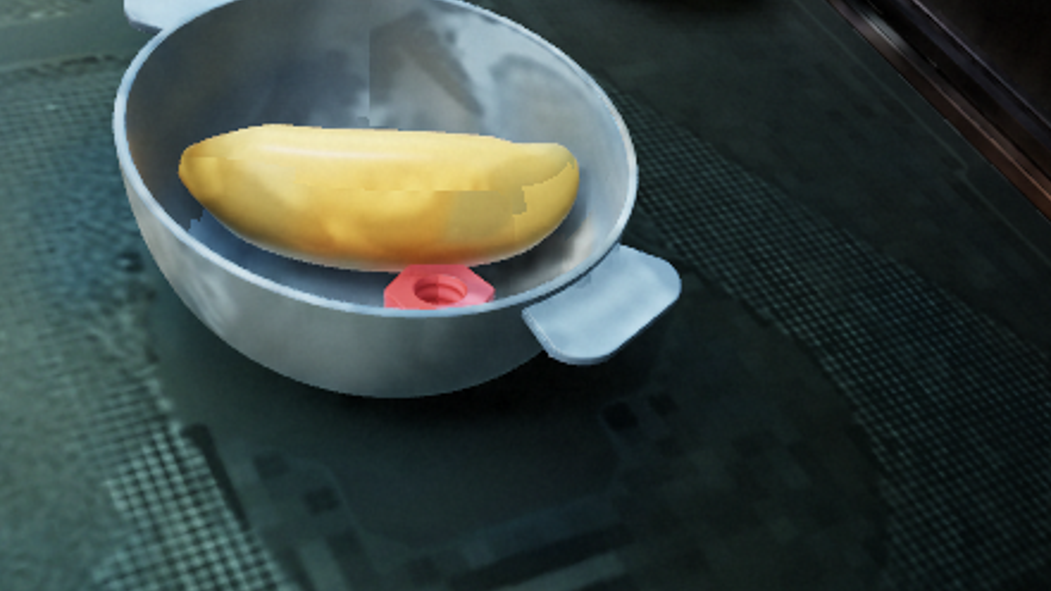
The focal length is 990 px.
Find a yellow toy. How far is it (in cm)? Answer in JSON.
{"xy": [496, 201], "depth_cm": 24.5}
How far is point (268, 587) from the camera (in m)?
0.209
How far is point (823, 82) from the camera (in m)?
0.382
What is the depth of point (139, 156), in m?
0.222
